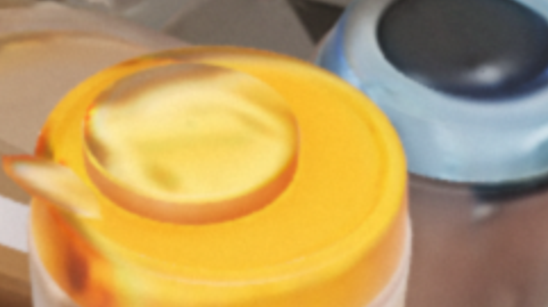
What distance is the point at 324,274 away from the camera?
0.302m

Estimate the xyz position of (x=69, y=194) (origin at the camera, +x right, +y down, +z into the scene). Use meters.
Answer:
(-0.052, 0.010, 0.313)

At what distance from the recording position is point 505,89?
0.434 meters

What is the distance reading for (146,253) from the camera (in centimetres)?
30.4

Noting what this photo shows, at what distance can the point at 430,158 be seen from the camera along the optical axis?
423 mm

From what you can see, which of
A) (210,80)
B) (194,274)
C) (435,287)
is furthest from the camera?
(435,287)

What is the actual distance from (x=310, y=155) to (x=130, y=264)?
62mm

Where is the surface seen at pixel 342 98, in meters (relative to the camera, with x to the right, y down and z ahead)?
(0.020, -0.016, 0.350)

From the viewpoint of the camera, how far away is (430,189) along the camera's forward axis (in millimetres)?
425

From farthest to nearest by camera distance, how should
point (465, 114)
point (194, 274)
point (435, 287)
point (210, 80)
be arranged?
point (435, 287), point (465, 114), point (210, 80), point (194, 274)

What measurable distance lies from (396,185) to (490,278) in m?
0.150

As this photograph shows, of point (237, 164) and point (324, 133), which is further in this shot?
point (324, 133)

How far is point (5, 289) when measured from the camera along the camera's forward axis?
591 millimetres

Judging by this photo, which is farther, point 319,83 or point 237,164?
point 319,83

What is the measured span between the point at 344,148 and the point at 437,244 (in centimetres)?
12.0

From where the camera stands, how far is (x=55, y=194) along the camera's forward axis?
31.3 centimetres

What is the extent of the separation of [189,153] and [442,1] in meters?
0.187

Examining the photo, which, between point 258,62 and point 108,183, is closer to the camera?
point 108,183

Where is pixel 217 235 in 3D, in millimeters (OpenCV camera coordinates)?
(-14, 21, 310)

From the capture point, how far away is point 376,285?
32.1 cm

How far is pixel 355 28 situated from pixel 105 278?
0.183 metres

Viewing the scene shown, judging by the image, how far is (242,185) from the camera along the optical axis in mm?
309

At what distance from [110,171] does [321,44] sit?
186 millimetres
